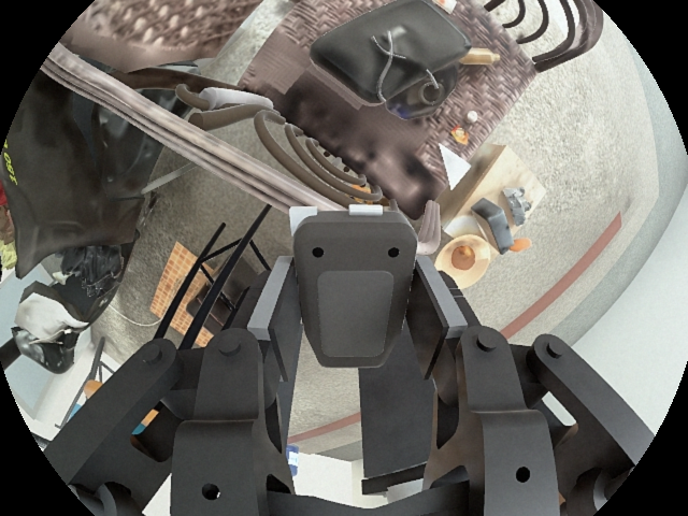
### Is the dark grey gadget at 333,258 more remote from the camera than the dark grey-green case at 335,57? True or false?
False

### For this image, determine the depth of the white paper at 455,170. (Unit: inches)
The depth is 18 inches.

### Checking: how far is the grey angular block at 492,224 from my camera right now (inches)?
I'd say 22 inches.

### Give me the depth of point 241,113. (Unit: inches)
It's roughly 10 inches from the lens.

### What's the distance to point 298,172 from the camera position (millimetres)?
Roughly 282 millimetres.

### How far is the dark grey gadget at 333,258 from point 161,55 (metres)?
Roughly 0.34 metres in a straight line.

